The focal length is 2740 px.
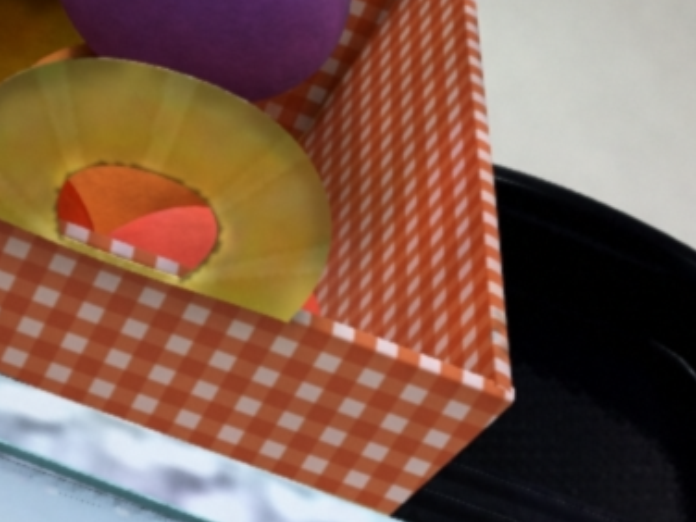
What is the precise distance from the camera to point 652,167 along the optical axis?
3.153ft

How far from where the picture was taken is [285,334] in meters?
0.576

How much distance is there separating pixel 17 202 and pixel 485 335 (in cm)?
11.2

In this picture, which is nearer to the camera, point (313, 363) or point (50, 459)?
point (50, 459)

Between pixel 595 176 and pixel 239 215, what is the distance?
1.264 ft

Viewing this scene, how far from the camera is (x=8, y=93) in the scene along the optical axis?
55.3 cm

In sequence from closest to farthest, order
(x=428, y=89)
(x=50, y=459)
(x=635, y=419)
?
1. (x=50, y=459)
2. (x=428, y=89)
3. (x=635, y=419)

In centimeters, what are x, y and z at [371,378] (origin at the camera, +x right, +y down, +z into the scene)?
(0.5, 2.5, 58.3)

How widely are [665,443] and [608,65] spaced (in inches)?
9.90

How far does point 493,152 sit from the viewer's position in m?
0.917

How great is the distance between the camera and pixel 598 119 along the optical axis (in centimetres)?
97.5

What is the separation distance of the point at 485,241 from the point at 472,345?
38mm

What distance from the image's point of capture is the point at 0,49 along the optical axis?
0.780 m

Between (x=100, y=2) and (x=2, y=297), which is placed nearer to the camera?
(x=2, y=297)

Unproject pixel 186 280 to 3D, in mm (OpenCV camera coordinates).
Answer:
(-33, 4, 566)

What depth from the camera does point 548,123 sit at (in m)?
0.955

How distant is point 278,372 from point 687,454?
247 millimetres

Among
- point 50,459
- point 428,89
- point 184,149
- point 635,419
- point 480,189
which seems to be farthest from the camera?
point 635,419

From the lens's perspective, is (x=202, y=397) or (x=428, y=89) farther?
(x=428, y=89)

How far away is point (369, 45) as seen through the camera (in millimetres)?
810

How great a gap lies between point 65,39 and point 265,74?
0.102m

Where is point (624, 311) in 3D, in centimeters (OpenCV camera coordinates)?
(8.5, 1.6, 84.2)

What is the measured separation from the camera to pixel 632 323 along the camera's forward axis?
0.844 metres
